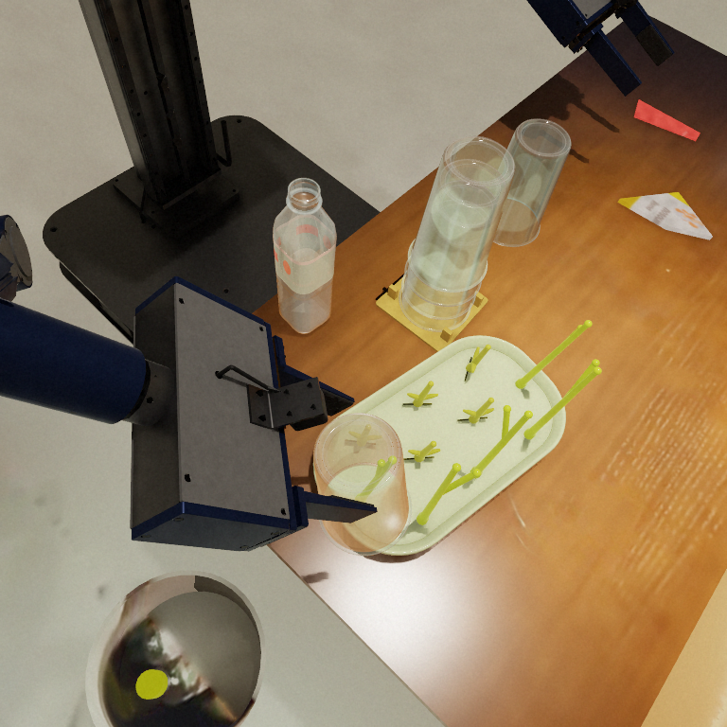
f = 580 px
true width of the clear plastic bottle:
6.4 cm
depth reading for the yellow cup holder at 448,335:
72.2 cm
lens-to-drying rack distance:
67.8 cm
